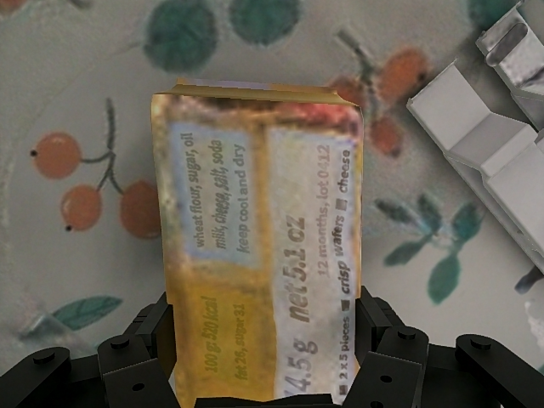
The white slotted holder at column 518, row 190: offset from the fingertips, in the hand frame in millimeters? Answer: 111 mm to the right, then 48 mm up, then 15 mm forward
